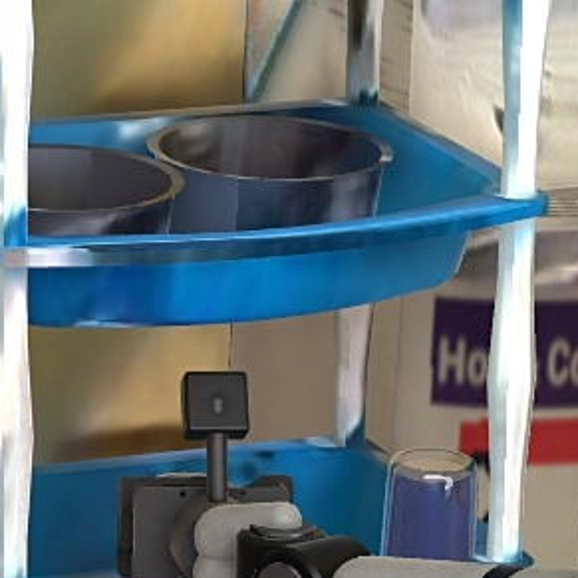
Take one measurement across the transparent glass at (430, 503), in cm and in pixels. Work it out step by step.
Actual size ≈ 6.4 cm
Edge pixels: (385, 500), (478, 507)
Size in pixels = √((478 - 385)² + (507 - 500)²) = 93 px
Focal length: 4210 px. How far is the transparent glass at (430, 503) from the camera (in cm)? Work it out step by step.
Distance from the camera = focal length · actual size / size in pixels = 4210 · 6.4 / 93 = 289.7 cm
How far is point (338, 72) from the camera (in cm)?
316.3
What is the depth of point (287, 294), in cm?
276.6
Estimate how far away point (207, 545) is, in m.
2.676
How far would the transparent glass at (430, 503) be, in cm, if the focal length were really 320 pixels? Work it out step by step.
Distance from the camera = focal length · actual size / size in pixels = 320 · 6.4 / 93 = 22.0 cm
